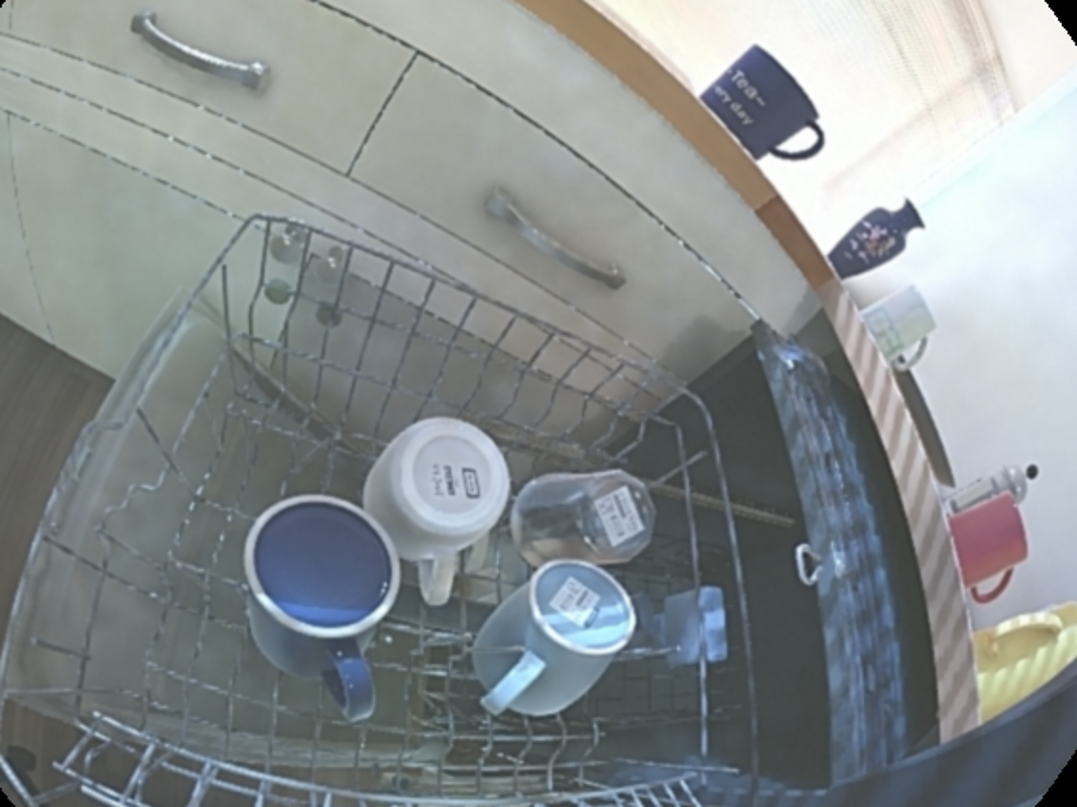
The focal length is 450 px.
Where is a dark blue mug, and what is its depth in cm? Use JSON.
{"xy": [347, 589], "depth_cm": 20.3}
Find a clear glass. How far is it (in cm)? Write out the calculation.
Pixel: (613, 533)
Opposite edges: (580, 474), (585, 561)
Size in pixels = √((585 - 580)² + (561 - 474)²) = 87 px
Physical size ≈ 5.9 cm
Depth = focal length × physical size / size in pixels = 450 × 5.9 / 87 = 30.5 cm
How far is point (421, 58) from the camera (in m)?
0.244
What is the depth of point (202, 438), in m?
0.365
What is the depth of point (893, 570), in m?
0.267
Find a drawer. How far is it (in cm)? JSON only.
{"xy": [301, 90], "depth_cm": 25.6}
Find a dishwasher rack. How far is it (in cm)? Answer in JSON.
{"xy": [691, 619], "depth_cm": 31.6}
